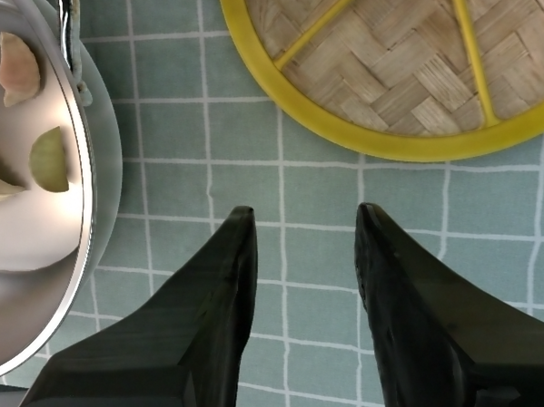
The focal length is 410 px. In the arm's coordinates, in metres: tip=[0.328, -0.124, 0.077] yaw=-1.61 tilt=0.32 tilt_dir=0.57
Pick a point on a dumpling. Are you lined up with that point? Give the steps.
Dumpling: at (16, 55)
Where the gripper would land: (343, 156)
Gap right in the image ≈ -0.207 m
Gap up in the image ≈ 0.067 m
Image right, in the arm's axes = (cos(yaw), sin(yaw)) = (cos(-1.61), sin(-1.61)) = (-0.039, -0.999)
Image up, in the arm's axes = (-sin(yaw), cos(yaw)) = (0.999, -0.039)
Move = gap right × image right + gap up × image up = -0.207 × (-0.039, -0.999) + 0.067 × (0.999, -0.039) = (0.075, 0.204) m
Target = tip + move = (0.328, -0.124) + (0.075, 0.204) = (0.403, 0.080) m
Distance to move = √(0.075² + 0.204²) = 0.217 m
Lined up (within 0.02 m)? 0.217 ≥ 0.02, so no
